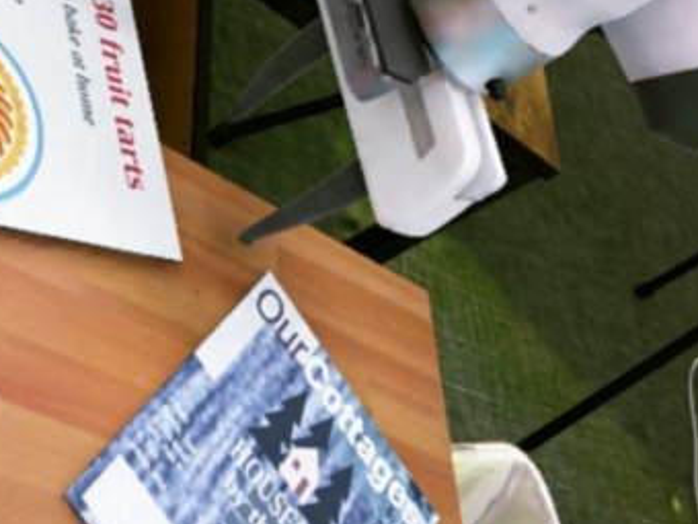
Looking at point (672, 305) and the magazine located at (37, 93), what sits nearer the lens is the magazine located at (37, 93).
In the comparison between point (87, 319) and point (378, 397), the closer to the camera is point (87, 319).
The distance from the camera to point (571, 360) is 2.42 m.
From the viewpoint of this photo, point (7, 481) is 0.80 m away.
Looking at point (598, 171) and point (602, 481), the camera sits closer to point (602, 481).
